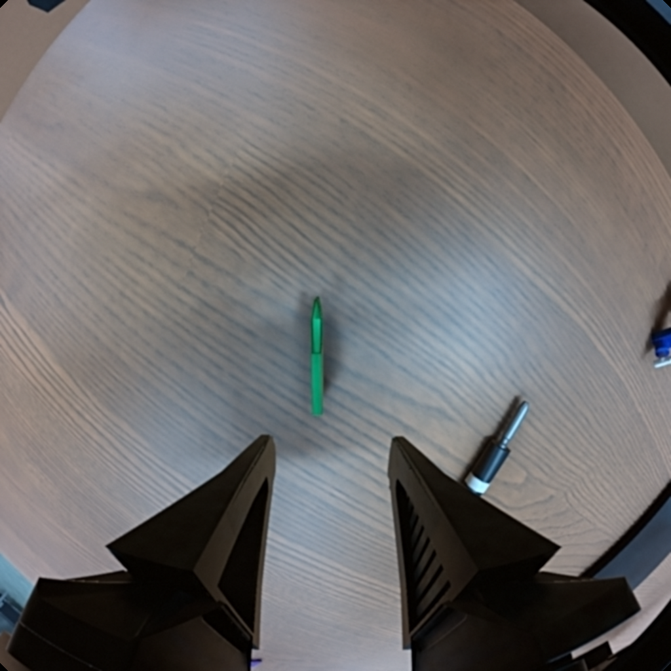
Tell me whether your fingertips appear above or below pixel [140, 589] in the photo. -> Above
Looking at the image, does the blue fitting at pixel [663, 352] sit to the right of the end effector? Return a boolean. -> True
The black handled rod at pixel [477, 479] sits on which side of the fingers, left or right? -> right
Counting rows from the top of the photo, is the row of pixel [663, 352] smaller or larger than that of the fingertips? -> Smaller
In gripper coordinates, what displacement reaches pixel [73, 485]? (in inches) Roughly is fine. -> left: 7, down: 4, forward: 1
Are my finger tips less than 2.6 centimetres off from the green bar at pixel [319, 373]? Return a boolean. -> False
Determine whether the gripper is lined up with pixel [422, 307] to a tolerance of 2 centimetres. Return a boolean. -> False
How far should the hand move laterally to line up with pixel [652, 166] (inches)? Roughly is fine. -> right: 9
